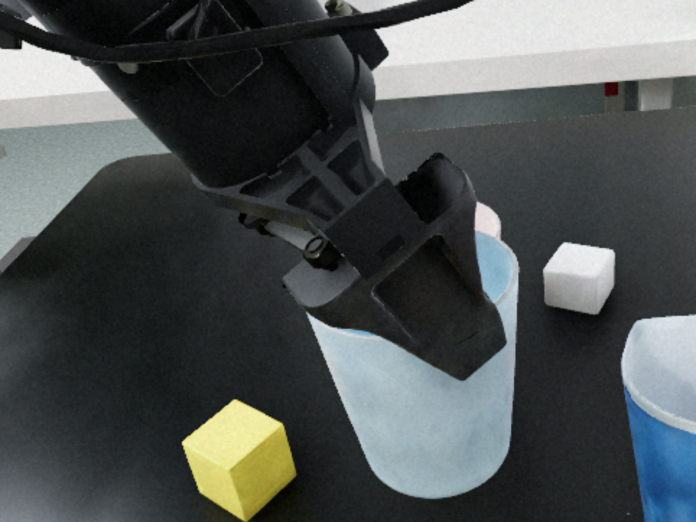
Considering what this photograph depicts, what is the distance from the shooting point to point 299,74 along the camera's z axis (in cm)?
21.3

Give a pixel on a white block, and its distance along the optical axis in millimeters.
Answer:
[573, 263], 468 millimeters

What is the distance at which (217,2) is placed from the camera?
191 mm

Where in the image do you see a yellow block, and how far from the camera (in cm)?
(244, 472), 37.0 cm

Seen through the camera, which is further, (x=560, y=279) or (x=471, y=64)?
(x=471, y=64)

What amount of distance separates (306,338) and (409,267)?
0.909 ft

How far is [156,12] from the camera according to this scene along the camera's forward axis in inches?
7.61

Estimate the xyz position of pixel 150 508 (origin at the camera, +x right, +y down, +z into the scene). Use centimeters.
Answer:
(-9.5, 11.9, 39.9)

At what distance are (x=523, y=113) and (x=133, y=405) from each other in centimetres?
107.2

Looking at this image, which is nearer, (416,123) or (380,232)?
(380,232)

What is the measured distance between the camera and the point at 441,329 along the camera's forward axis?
24.1 centimetres

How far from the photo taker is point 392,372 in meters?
0.26

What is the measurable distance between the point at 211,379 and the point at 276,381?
0.132ft

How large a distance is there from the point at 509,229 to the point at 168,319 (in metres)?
0.24

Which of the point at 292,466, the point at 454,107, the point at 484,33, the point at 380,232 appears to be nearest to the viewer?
the point at 380,232

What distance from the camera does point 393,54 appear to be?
81.9cm

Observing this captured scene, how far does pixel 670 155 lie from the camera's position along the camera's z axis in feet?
2.05

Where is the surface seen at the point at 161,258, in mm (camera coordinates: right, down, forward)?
(-140, -2, 615)

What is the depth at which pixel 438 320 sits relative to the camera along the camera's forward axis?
0.24 metres
